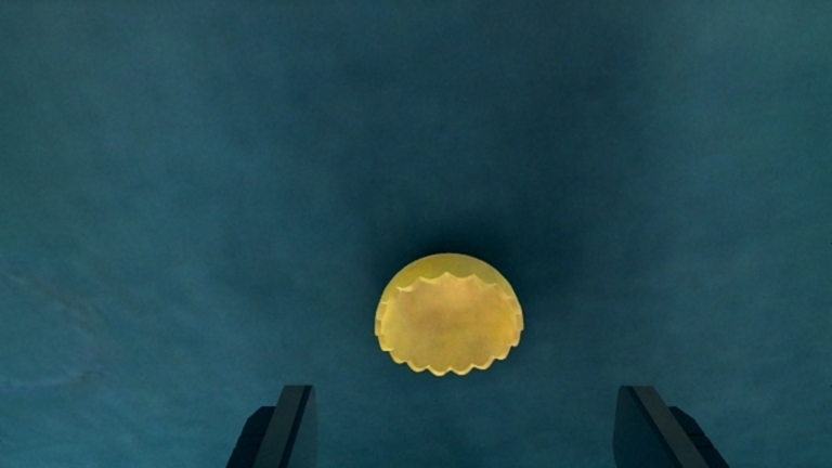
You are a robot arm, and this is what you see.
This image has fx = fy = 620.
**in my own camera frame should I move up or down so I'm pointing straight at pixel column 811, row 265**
Up

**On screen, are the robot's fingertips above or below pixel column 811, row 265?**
Below

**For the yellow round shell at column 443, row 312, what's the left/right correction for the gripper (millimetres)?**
Left: 3 millimeters

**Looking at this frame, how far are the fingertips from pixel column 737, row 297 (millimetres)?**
About 118 millimeters

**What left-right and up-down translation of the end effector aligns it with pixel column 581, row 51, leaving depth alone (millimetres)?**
Right: 29 millimeters, up: 86 millimeters

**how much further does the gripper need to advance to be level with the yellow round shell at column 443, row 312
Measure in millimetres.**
About 65 millimeters

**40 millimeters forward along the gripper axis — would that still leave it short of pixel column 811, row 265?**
Yes

